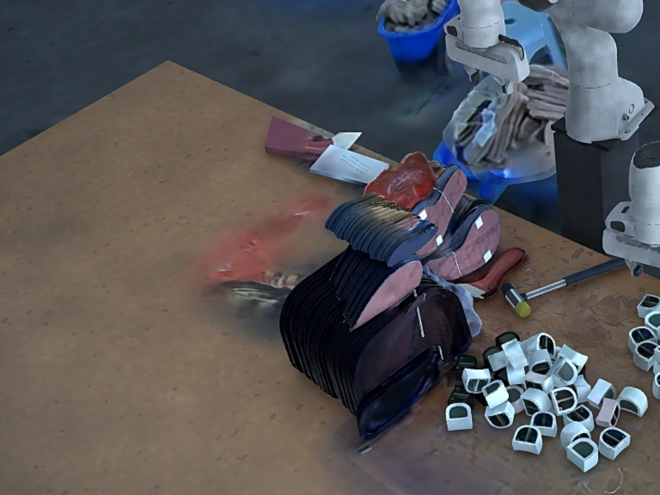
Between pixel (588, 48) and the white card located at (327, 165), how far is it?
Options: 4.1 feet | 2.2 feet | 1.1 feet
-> 2.2 feet
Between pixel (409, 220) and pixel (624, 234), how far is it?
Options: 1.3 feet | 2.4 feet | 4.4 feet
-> 1.3 feet
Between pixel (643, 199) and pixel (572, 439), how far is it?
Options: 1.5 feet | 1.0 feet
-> 1.5 feet
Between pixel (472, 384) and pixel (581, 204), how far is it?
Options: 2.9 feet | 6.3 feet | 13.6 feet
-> 2.9 feet
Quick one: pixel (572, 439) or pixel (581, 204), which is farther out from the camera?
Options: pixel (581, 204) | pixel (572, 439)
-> pixel (581, 204)
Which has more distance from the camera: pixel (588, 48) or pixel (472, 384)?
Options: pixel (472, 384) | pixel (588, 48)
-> pixel (588, 48)
